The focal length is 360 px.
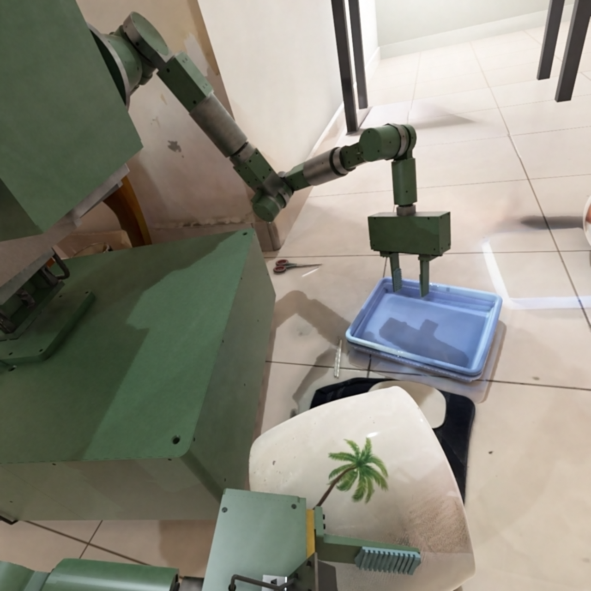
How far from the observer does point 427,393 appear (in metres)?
0.65

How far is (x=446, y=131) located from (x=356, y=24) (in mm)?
879

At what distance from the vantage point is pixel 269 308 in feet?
2.72

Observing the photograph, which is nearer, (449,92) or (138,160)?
(138,160)

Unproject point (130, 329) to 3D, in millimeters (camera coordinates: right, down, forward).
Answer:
(-276, 58, 606)

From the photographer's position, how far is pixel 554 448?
1.796 ft

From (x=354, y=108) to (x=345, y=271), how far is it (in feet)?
4.11

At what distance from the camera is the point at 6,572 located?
23.0 centimetres

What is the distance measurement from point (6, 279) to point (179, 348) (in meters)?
0.26

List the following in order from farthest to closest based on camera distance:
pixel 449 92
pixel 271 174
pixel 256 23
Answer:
pixel 449 92
pixel 256 23
pixel 271 174

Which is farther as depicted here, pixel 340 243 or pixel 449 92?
pixel 449 92

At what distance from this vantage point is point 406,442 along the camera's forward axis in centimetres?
37.1

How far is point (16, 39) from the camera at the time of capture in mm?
367

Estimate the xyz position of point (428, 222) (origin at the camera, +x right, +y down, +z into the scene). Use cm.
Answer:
(23.6, -13.0, 64.3)

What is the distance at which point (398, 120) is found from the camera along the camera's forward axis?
6.262ft

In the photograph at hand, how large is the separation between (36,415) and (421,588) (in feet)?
1.71

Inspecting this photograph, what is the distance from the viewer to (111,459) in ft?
1.38
